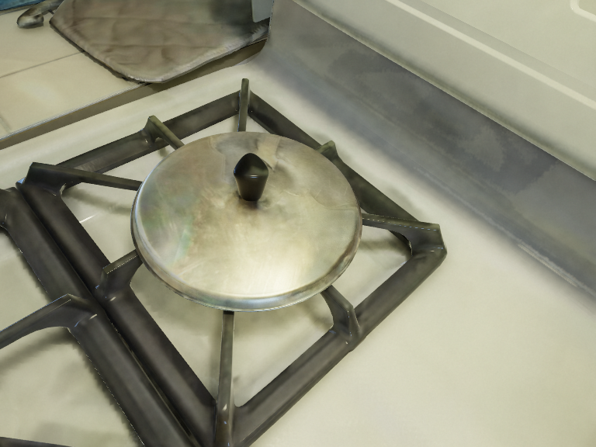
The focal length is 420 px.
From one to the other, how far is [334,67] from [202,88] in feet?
0.448

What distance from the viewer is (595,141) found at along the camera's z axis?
228mm

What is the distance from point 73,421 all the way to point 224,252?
140 mm

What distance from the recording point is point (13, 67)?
40.1cm

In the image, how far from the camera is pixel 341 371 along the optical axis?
268 mm

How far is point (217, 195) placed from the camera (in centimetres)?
28.1

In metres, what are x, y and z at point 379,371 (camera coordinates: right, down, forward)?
(0.052, 0.095, 0.271)

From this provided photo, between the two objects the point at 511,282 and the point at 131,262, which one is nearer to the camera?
the point at 131,262

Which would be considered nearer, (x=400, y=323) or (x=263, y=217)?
(x=263, y=217)

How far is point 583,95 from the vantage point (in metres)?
0.228

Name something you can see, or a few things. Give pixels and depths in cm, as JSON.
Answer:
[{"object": "burner grate", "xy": [133, 381], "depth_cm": 24.4}, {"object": "silver pot lid", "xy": [303, 223], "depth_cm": 27.7}]

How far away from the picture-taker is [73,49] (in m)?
0.429

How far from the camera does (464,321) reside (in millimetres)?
301

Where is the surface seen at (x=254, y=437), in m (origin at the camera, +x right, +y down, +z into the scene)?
(-0.024, 0.119, 0.234)

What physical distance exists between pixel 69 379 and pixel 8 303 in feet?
0.254

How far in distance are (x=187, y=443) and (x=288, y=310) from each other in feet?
0.394

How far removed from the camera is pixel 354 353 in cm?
27.7

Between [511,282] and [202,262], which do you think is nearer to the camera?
[202,262]
